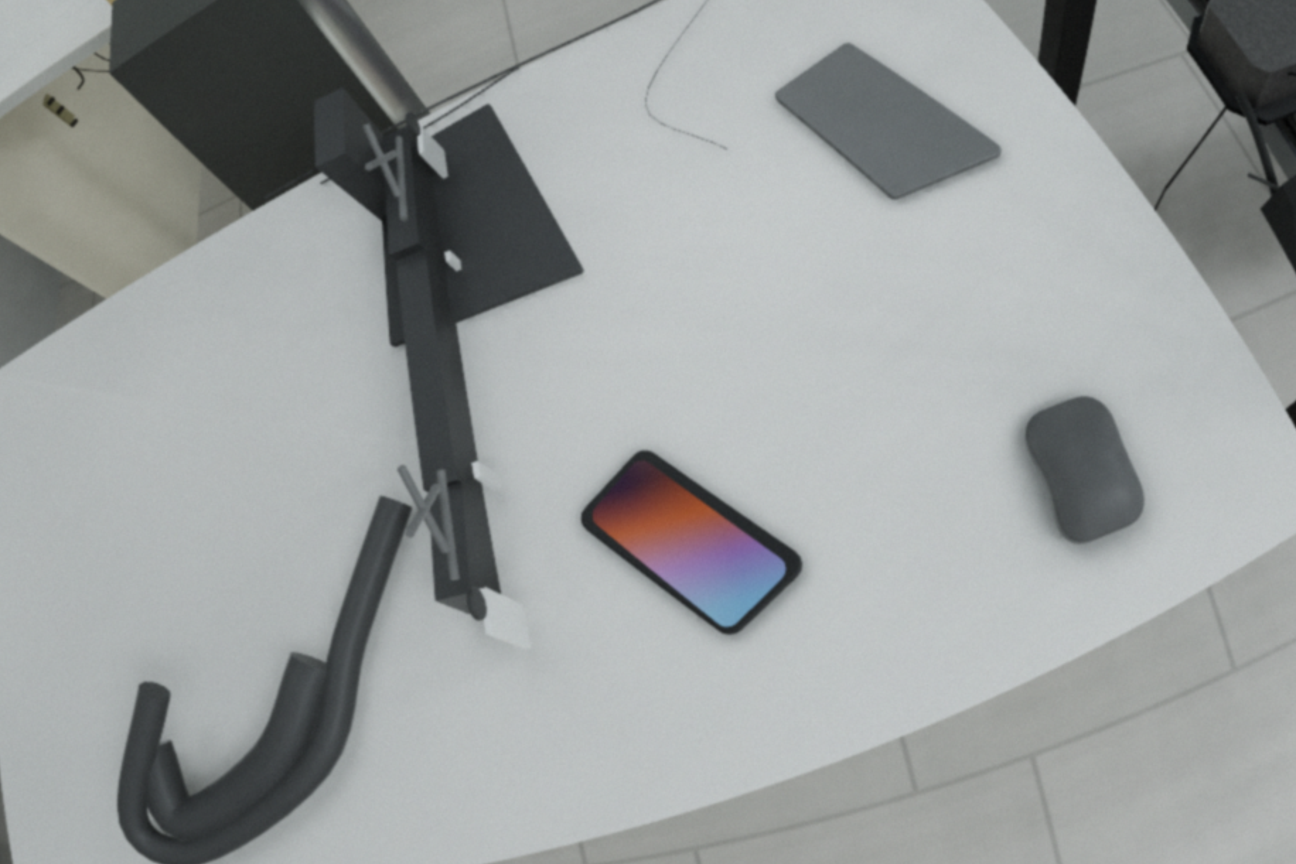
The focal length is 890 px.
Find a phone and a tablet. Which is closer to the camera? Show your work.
Phone: pixel (665, 529), depth: about 59.9 cm
Tablet: pixel (862, 98), depth: about 68.7 cm
Compare the depths: 59.9 < 68.7
Closer: phone
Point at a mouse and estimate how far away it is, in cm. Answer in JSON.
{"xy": [1104, 499], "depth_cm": 48.7}
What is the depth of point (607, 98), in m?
0.778
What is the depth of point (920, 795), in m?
1.059
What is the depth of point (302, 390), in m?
0.757
